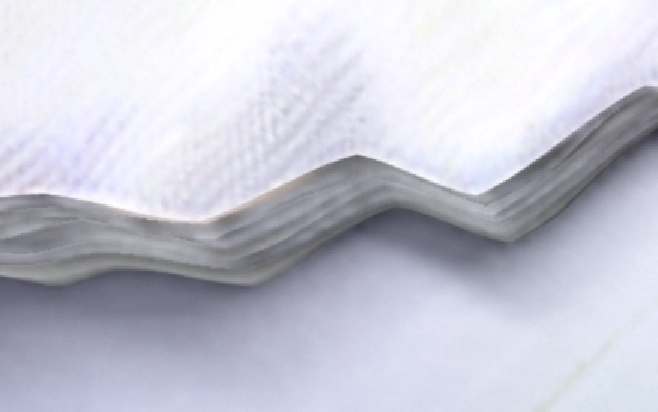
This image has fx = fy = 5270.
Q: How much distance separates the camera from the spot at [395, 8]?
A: ~2.18m
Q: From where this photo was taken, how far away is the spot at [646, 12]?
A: ~2.17m
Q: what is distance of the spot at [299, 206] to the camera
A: ~2.20m
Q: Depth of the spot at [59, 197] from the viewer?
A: ~2.19m
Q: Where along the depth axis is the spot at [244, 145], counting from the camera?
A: ~2.18m
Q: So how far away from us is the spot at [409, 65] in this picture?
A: ~2.18m
